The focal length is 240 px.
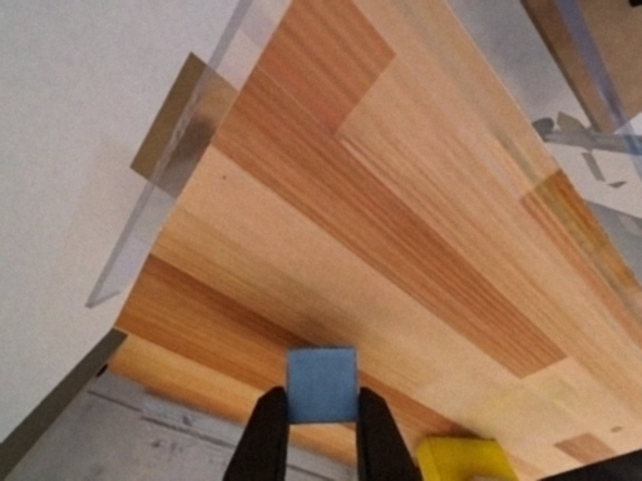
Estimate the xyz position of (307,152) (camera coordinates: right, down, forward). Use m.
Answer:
(-0.005, -0.032, 0.086)

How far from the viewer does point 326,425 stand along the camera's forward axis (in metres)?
0.18

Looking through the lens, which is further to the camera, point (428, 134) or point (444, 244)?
point (444, 244)

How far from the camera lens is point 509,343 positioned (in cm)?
13.6

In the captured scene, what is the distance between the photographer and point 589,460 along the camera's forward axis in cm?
21.0

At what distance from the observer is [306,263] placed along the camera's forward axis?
0.11 metres

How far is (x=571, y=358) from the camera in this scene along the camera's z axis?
0.467 ft

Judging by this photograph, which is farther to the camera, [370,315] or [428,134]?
[370,315]

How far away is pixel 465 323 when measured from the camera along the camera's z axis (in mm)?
128

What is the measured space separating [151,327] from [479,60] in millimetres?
186

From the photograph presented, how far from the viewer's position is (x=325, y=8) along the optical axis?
6.7 cm

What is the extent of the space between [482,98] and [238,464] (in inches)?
5.57

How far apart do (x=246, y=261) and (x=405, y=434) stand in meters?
0.19

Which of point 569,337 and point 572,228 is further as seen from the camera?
point 569,337

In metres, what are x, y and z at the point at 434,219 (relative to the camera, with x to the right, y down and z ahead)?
(0.048, -0.009, 0.099)

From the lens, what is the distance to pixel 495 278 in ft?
0.37

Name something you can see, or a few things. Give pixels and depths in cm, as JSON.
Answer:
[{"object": "blue block", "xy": [330, 371], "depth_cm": 9.8}]

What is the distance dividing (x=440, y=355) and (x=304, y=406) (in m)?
0.09
